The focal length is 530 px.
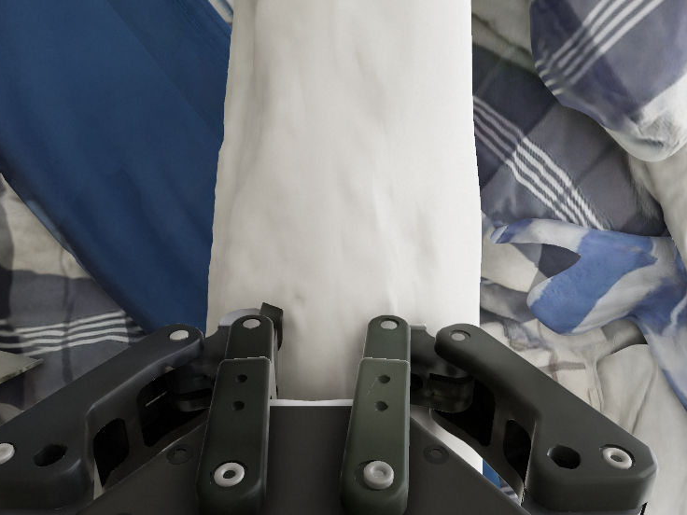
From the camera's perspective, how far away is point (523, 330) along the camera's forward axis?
0.680 metres

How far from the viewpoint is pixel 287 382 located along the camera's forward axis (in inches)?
6.11

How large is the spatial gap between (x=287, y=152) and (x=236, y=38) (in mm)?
83

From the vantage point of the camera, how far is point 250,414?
10.6cm

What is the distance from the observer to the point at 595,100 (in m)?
0.488

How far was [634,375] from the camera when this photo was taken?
66.9cm

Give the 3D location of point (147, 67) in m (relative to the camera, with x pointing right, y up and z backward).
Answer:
(-0.254, 0.247, -0.688)

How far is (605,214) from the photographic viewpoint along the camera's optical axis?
0.579m

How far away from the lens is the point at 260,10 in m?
0.166

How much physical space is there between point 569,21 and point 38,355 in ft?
2.377

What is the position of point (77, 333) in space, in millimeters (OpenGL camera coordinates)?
(-344, -99, -690)

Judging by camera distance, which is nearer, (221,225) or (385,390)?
(385,390)

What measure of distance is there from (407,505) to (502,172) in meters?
0.554

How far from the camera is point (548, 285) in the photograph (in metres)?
0.628

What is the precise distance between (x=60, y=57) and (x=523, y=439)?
0.769 m

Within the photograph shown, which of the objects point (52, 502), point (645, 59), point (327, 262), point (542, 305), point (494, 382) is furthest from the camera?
point (542, 305)

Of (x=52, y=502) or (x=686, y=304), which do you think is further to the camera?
(x=686, y=304)

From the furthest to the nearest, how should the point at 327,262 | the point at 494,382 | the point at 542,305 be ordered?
1. the point at 542,305
2. the point at 327,262
3. the point at 494,382

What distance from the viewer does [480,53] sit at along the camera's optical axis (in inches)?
23.97

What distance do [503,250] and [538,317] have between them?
0.357 ft

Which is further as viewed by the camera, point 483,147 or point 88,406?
point 483,147

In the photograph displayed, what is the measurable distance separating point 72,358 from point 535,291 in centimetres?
59.3

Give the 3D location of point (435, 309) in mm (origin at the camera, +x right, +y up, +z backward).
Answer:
(27, -15, -157)
